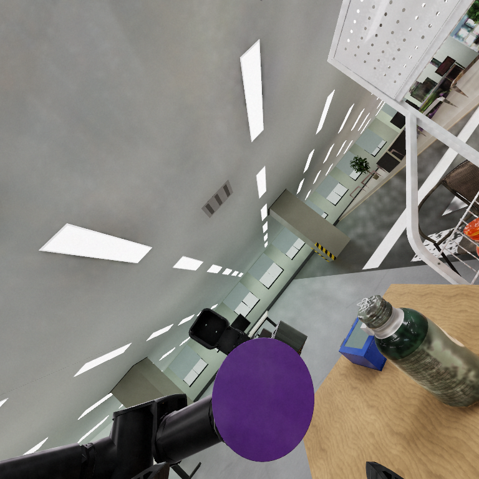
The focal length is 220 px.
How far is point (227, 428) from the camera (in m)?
0.127
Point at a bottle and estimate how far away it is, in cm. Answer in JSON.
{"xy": [398, 335], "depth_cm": 23.4}
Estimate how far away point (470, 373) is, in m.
0.221
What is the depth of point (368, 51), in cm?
43.0
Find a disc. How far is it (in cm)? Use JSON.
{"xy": [250, 395], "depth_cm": 13.4}
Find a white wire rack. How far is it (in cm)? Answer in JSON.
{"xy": [398, 90], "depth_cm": 44.7}
